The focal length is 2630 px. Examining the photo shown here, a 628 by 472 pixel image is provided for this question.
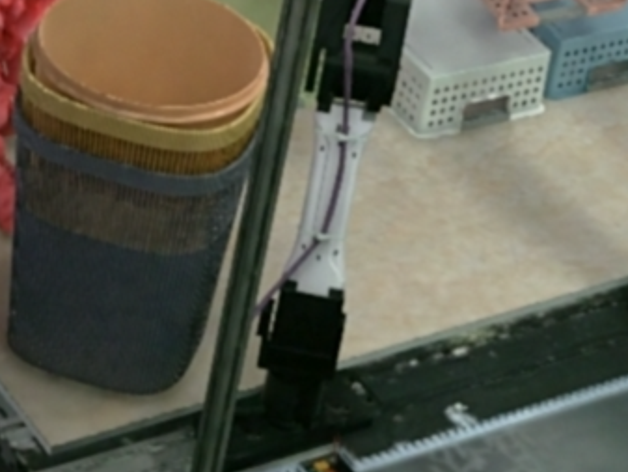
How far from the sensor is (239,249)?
2146mm

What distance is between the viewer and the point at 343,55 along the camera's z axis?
2.642m

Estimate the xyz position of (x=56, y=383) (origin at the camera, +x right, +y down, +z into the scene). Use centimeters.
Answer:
(-26.9, 15.4, 277.2)

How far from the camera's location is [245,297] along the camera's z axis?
7.107 ft

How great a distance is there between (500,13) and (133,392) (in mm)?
748

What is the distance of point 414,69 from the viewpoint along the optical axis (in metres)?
3.233

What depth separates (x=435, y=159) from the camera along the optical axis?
3.222 meters

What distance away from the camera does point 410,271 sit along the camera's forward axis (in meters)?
3.031

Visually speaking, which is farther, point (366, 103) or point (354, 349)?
point (354, 349)

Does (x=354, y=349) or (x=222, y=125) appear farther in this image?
(x=354, y=349)

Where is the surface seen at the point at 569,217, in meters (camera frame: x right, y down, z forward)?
(0.308, -0.022, 3.171)

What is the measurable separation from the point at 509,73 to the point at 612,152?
0.164 metres

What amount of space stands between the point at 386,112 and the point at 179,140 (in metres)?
0.771

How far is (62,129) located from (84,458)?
353mm

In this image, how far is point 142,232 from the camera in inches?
103.52

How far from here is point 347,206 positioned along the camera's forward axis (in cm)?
266.8
